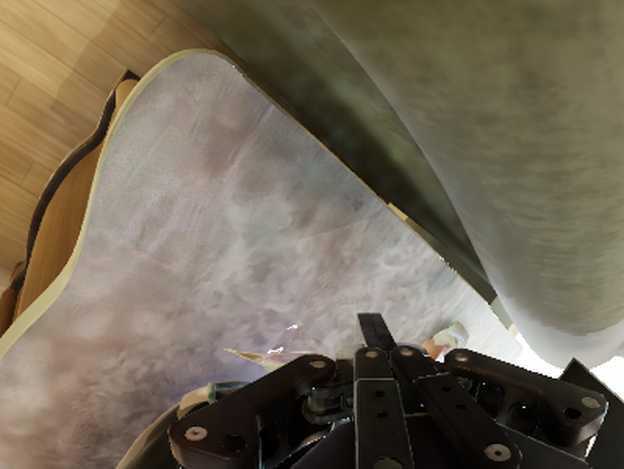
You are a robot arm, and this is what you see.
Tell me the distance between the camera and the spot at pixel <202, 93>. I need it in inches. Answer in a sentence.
In this image, the depth of the spot at pixel <202, 93> is roughly 5.2in.

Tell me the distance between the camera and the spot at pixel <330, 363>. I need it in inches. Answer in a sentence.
In this image, the depth of the spot at pixel <330, 363> is roughly 4.5in.

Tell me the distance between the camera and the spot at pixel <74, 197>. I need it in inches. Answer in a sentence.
In this image, the depth of the spot at pixel <74, 197> is roughly 14.0in.

